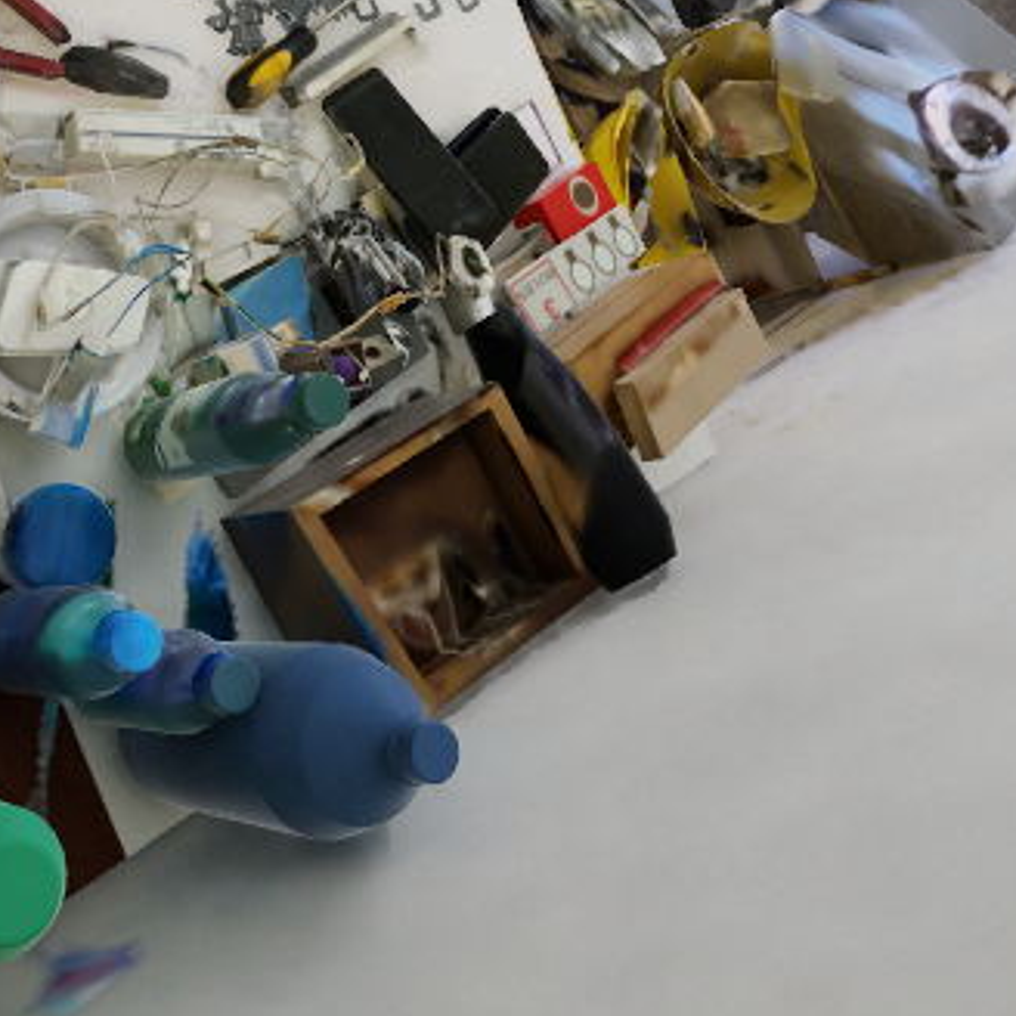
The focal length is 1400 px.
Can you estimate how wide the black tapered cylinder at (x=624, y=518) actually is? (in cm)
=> About 6.3 cm
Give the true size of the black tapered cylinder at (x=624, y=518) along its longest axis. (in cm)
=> About 22.8 cm
